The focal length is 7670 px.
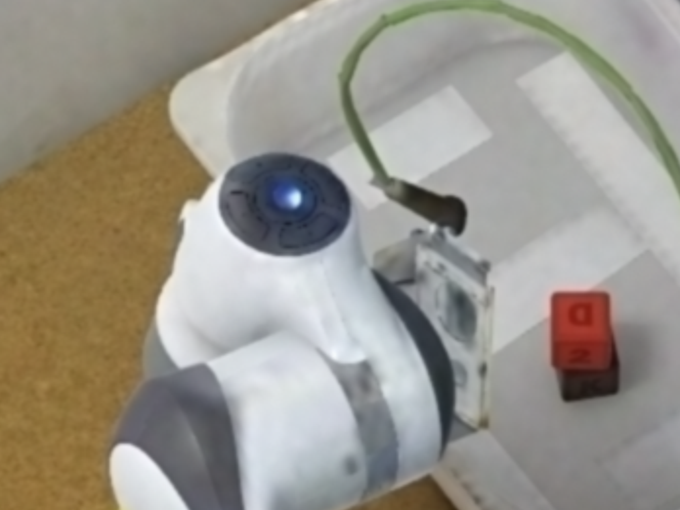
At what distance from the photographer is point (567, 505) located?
4.421 m

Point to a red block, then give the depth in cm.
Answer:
(583, 335), 440.0 cm

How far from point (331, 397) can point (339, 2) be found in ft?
2.175

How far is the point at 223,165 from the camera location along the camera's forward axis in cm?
442.8

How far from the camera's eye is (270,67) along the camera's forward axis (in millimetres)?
4491

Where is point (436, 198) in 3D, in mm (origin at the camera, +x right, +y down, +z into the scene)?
(52, -30, 4102)

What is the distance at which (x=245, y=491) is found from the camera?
383.9cm

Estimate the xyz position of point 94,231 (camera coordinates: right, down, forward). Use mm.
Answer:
(-145, -14, 4526)

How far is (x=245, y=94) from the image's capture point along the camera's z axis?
14.695 feet

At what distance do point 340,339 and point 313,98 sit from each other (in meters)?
0.669

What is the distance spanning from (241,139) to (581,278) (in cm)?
21.6

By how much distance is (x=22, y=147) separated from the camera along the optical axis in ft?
14.861

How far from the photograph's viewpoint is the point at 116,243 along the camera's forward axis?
4.521 meters

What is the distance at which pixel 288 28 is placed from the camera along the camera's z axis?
4.482m
